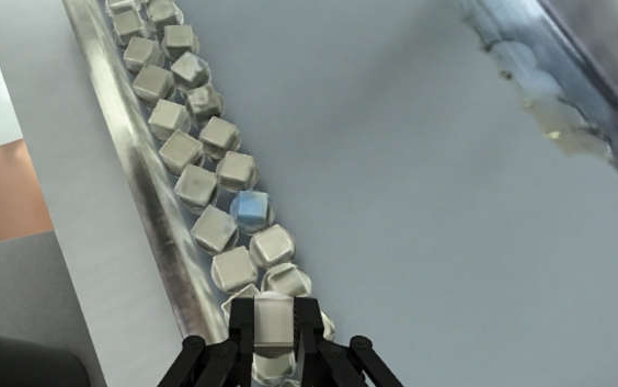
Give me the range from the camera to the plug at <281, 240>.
24.1 cm.
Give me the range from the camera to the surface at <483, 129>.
31.7 cm.
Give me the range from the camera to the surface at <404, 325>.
25.9 cm.
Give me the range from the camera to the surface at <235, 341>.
14.3 cm.
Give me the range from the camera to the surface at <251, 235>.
26.6 cm.
